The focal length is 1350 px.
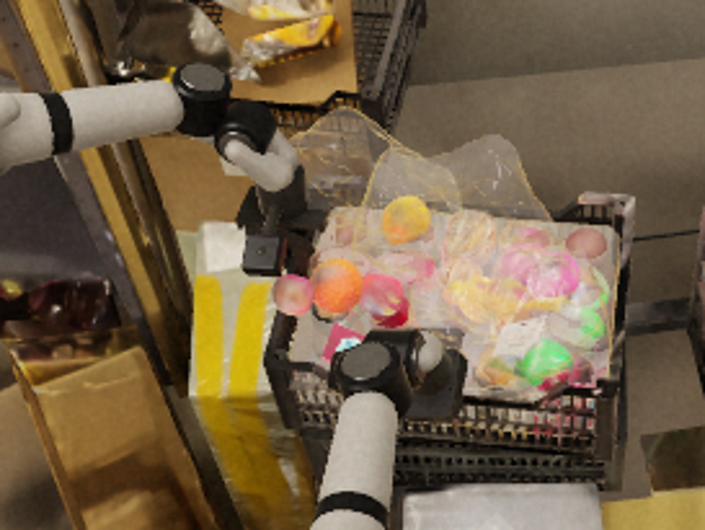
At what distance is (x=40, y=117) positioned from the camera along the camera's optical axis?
1345 mm

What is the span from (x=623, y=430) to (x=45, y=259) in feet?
4.825

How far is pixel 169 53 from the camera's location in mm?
1976

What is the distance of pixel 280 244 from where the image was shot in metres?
1.455

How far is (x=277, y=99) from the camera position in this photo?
2008 mm

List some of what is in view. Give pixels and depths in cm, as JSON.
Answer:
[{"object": "black crate", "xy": [605, 399], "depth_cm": 140.9}]

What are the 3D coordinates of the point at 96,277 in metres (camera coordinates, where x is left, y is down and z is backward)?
(0.493, 0.025, -2.648)

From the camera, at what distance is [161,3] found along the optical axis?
2039 millimetres

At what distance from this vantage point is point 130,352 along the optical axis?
252.9 centimetres

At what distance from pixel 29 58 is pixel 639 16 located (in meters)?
1.385

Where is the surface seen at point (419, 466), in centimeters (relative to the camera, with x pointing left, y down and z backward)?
(-8.3, 24.9, -166.9)

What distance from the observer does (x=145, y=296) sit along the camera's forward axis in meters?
2.511

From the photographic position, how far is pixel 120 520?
2.428 m
